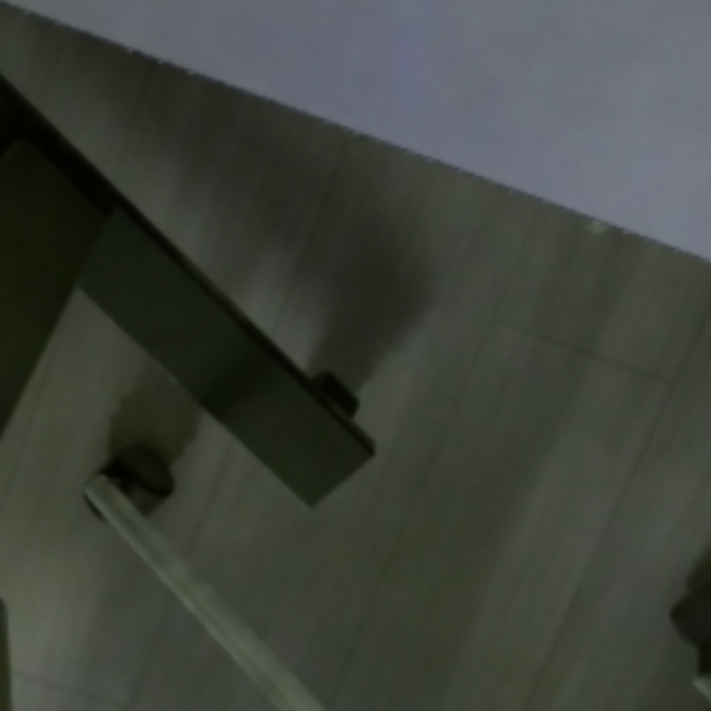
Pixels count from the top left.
The distance from the camera to the point at x=473, y=196 is 4.4 feet.
The point at x=646, y=662 lies at roughly 4.9 feet from the camera.
Of the point at x=704, y=119 and the point at x=108, y=94, the more remote from the camera is the point at x=108, y=94.
The distance from the point at x=646, y=662 to the point at x=42, y=223 is 2.1 feet.
